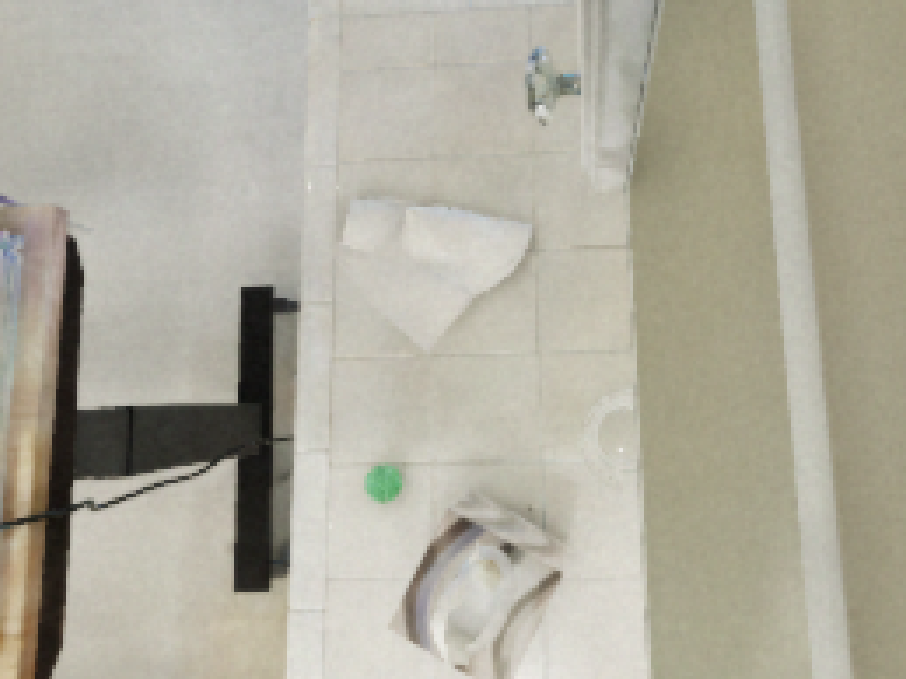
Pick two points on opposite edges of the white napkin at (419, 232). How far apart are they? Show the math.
Physical size ~ 15.6 cm
Endpoints: (383, 196), (480, 293)
Size in the image = sqrt((480 - 383)**2 + (293 - 196)**2) = 137 px
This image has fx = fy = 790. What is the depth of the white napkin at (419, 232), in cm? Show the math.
Distance from the camera = focal length * physical size / size in the image = 790 * 15.6 / 137 = 90.0 cm
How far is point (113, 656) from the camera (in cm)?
168.7
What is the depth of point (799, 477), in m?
0.109
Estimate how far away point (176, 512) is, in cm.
174.0
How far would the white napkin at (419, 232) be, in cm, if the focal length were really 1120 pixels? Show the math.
Distance from the camera = focal length * physical size / size in the image = 1120 * 15.6 / 137 = 127.5 cm
